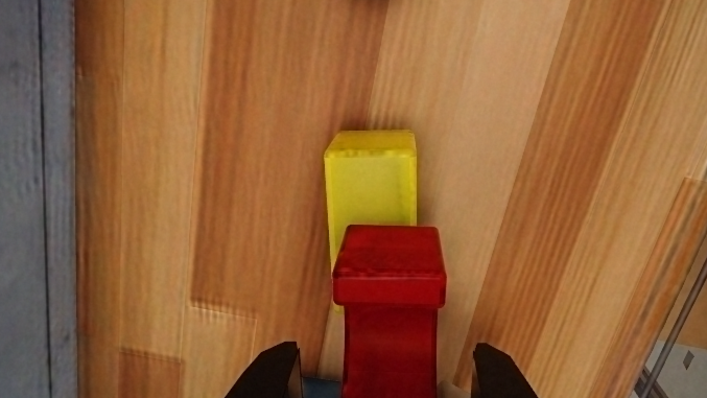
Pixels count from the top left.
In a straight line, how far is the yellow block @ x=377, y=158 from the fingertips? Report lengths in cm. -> 6.5 cm
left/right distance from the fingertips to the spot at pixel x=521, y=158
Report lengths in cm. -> Right 5.0 cm
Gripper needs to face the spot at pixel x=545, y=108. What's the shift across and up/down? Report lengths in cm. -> Right 5.7 cm, up 7.3 cm
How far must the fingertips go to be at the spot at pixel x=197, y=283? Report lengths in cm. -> 9.4 cm
